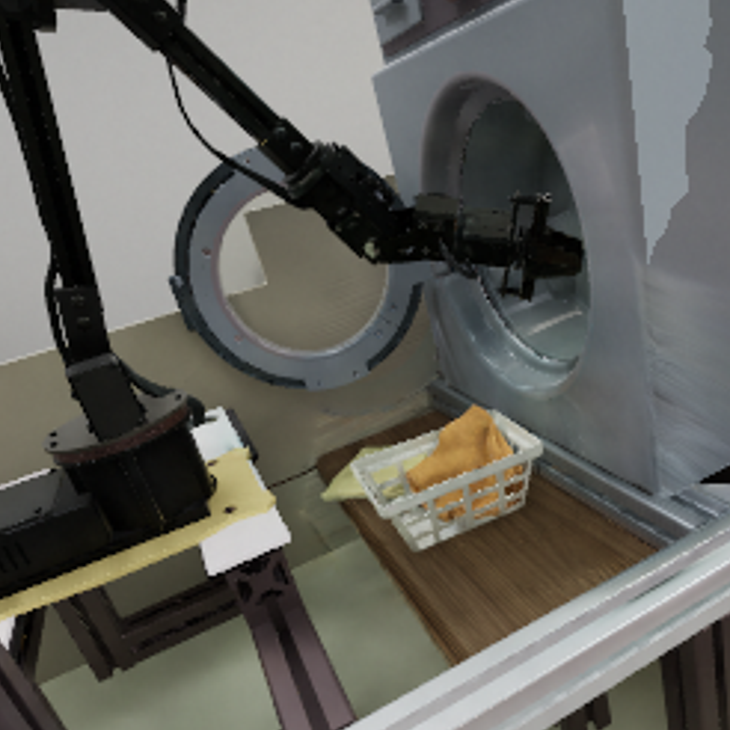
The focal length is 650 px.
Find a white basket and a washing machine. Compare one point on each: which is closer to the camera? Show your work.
White basket: at (416, 529), depth ≈ 58.5 cm
Washing machine: at (666, 90), depth ≈ 38.0 cm
Depths: 38.0 < 58.5
Closer to the camera: washing machine
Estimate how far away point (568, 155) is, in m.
0.43
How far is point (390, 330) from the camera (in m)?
0.70
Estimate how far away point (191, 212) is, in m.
0.63
